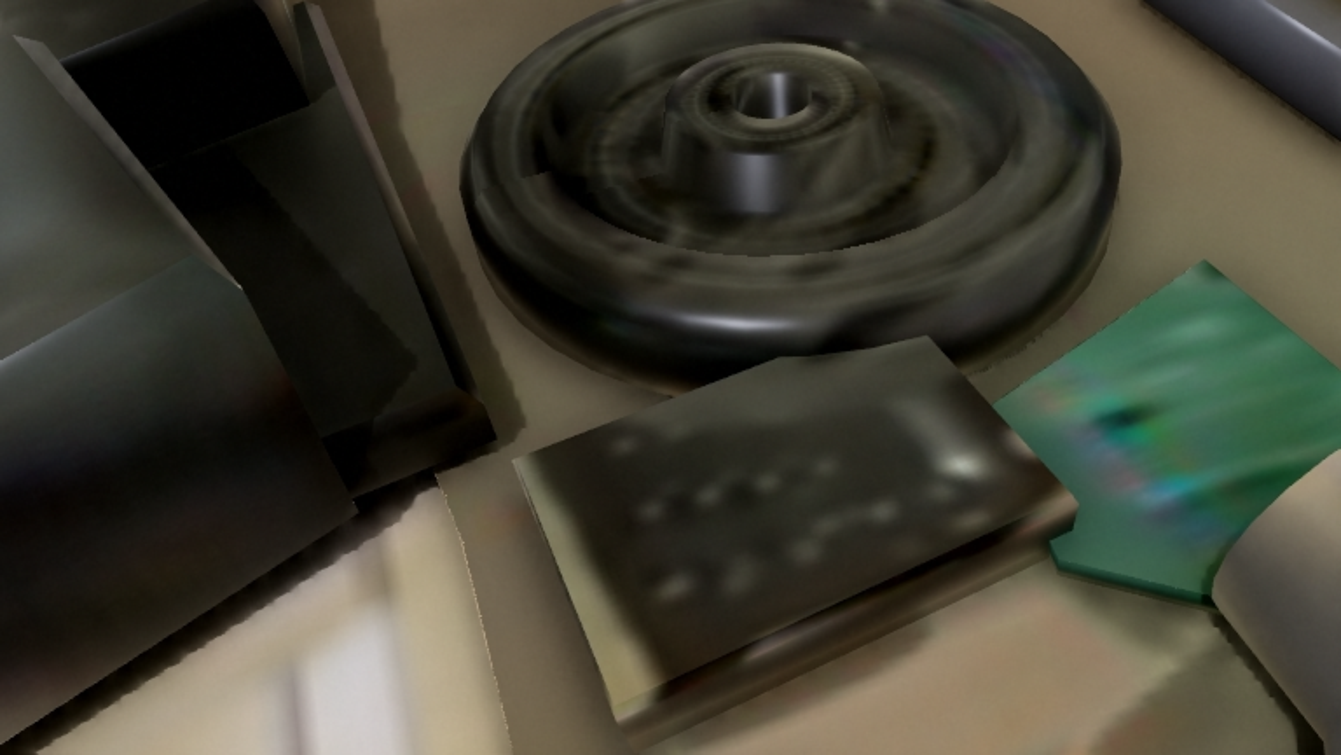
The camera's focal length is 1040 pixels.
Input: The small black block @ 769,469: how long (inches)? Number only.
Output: 2.5
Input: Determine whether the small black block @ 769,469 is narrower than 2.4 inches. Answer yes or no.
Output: yes
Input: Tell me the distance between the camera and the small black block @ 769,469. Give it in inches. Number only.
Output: 5.5
